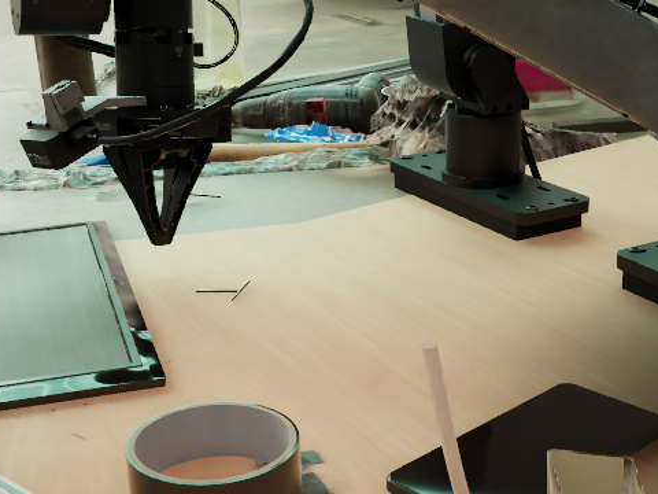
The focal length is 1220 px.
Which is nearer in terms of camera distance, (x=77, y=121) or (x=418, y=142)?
(x=77, y=121)

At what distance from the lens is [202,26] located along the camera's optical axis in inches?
62.97

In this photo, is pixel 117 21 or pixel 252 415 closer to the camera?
pixel 252 415

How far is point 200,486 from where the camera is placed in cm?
55.5

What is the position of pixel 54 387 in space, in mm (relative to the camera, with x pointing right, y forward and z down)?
(-160, 708, 82)

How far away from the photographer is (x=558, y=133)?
3.953 ft

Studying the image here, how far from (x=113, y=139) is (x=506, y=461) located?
13.61 inches

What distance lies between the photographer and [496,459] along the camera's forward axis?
2.011ft

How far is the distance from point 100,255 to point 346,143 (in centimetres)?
41.6

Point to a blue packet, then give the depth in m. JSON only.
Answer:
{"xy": [300, 133], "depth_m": 1.310}

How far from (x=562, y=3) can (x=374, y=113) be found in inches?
26.67

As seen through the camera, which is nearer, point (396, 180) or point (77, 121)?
point (77, 121)

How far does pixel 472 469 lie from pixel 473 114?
0.45m

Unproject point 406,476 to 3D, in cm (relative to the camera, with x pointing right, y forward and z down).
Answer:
(3.8, 59.9, 11.2)

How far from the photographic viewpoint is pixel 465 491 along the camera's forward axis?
1.013 ft

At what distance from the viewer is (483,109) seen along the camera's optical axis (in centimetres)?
96.7

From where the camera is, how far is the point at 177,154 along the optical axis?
2.922ft

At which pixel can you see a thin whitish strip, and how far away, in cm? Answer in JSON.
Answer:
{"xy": [446, 426], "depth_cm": 29.3}

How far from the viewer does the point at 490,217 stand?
3.196 feet
